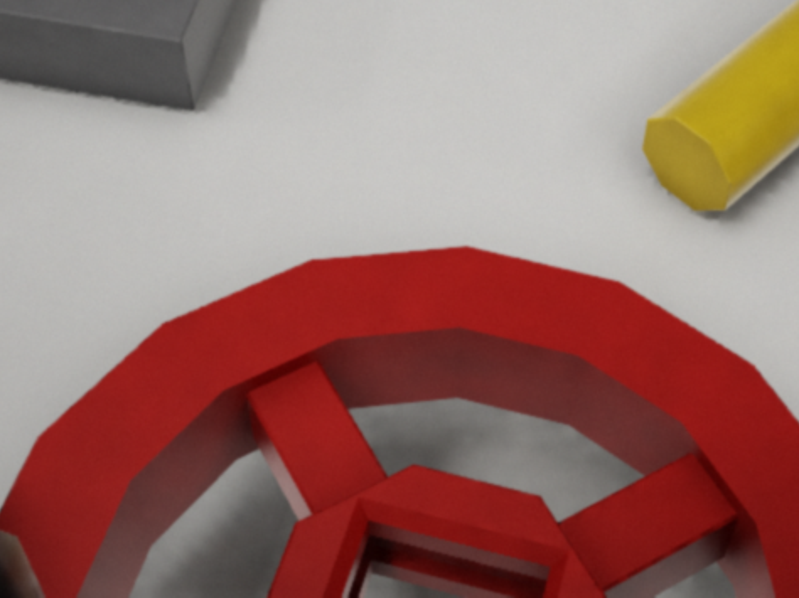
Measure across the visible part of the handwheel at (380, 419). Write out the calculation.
Actual size ≈ 2.8 cm
Edge pixels: (380, 254), (380, 576)
Size in the image = 576 - 254 = 322 px
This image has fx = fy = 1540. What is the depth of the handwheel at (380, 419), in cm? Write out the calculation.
Distance = focal length × actual size / size in the image = 1540 × 2.8 / 322 = 13.4 cm
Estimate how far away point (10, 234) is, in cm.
17.8
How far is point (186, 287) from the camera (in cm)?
17.5
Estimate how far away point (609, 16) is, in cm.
20.4
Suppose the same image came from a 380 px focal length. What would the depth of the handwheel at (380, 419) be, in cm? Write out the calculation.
Distance = focal length × actual size / size in the image = 380 × 2.8 / 322 = 3.3 cm
